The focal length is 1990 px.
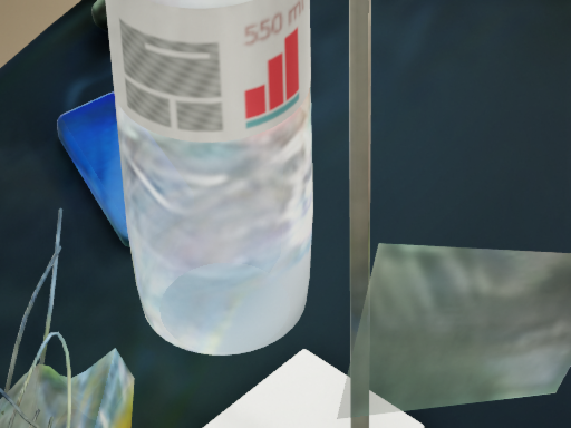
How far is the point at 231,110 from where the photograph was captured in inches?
24.99

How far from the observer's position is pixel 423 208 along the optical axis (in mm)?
776

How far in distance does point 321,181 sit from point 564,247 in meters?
0.101

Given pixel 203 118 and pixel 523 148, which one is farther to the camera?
pixel 523 148

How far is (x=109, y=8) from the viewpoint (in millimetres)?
632

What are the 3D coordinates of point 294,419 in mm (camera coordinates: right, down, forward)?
(3, 70, 679)

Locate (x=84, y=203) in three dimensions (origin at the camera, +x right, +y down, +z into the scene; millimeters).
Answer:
(-79, -4, 783)

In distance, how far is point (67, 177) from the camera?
2.607 ft

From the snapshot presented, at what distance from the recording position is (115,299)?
0.741 m

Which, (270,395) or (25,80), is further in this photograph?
(25,80)

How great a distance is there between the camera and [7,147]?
0.810 metres

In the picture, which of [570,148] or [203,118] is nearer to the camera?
[203,118]

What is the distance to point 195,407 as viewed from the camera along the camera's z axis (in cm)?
69.9

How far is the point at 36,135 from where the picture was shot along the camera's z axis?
815 millimetres

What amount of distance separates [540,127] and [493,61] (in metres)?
0.048

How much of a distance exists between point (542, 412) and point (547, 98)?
0.178m

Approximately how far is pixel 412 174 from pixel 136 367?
0.148 m
